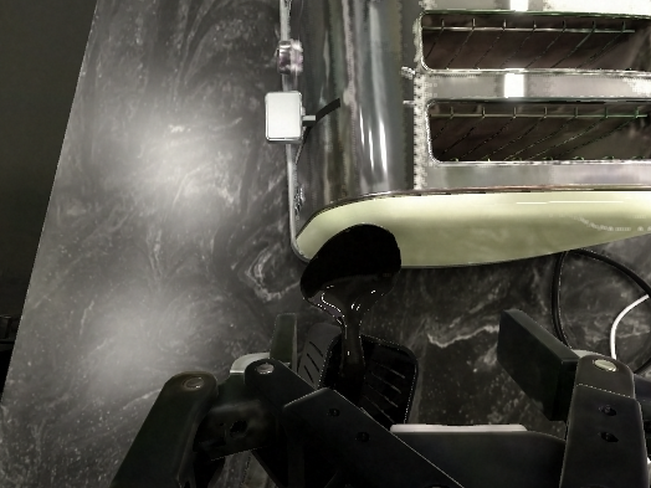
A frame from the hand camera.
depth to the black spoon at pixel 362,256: 223mm.
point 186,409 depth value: 90mm.
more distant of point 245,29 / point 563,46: Point 245,29.
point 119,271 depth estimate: 339mm.
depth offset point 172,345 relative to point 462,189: 133mm.
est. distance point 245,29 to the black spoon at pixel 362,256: 289mm.
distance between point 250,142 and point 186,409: 315mm.
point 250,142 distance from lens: 372mm.
